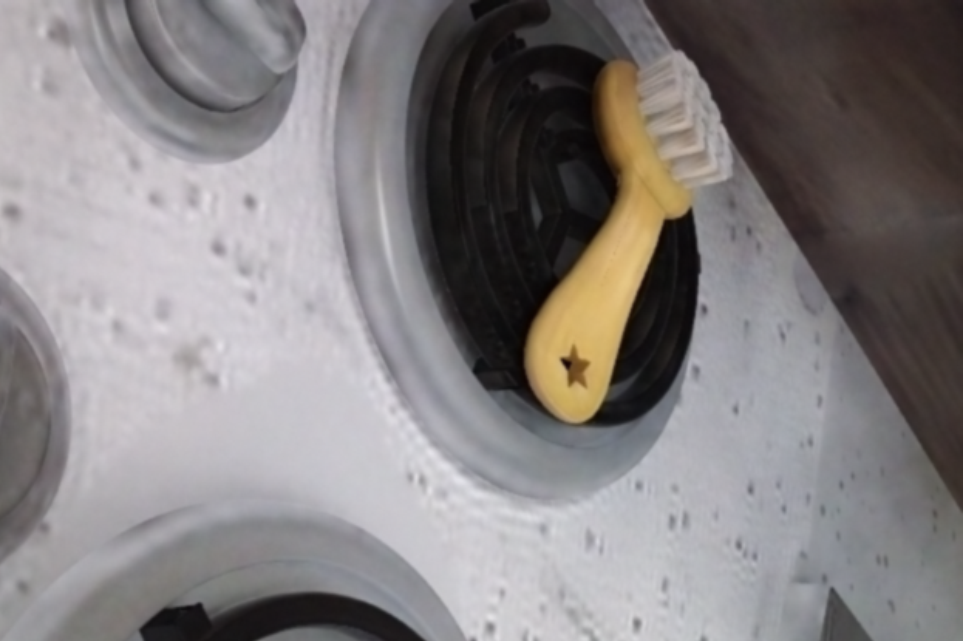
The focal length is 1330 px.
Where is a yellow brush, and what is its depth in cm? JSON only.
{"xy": [637, 125], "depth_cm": 30.1}
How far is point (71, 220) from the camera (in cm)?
22.6
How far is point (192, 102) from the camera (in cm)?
24.4
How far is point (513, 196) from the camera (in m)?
0.294
